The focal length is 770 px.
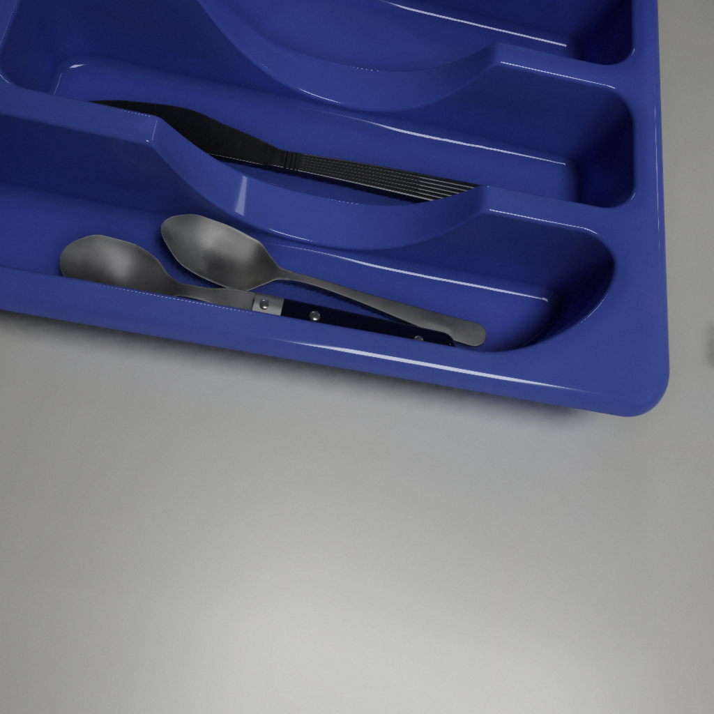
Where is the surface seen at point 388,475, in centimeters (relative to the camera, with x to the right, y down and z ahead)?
(1.2, 4.3, 28.3)

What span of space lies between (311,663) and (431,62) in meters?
0.260

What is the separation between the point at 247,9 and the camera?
0.345 metres

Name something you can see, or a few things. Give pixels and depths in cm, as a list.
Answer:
- silver spoon (226, 261): 29.7 cm

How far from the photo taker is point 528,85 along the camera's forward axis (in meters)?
0.311

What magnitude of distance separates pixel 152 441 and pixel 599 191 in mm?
205

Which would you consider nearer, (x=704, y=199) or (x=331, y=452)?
(x=331, y=452)

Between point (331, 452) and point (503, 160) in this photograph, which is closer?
point (331, 452)

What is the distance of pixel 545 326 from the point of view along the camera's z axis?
314mm

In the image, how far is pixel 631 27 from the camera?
1.060ft

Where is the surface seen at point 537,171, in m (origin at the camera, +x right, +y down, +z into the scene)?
(0.080, -0.082, 0.341)

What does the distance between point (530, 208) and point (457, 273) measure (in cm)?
4.4

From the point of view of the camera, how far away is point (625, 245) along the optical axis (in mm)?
282

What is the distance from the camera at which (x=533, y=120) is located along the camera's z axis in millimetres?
327

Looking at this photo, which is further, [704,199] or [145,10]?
[704,199]

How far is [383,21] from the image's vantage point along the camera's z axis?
1.169ft

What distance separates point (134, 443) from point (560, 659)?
0.550ft

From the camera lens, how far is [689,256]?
34.1cm
